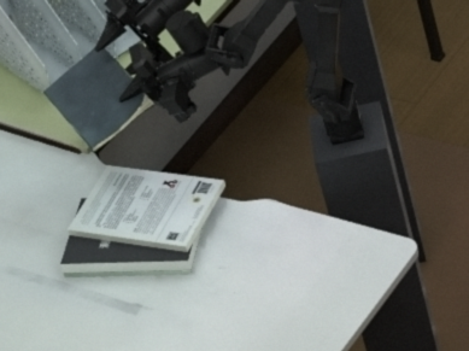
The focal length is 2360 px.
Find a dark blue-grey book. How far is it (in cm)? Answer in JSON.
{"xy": [82, 89], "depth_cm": 454.4}
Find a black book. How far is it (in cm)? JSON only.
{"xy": [81, 261], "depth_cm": 448.9}
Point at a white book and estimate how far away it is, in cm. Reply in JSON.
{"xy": [170, 221], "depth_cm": 449.0}
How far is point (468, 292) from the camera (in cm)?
522.9
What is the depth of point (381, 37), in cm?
594.8
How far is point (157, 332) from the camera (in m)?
4.36
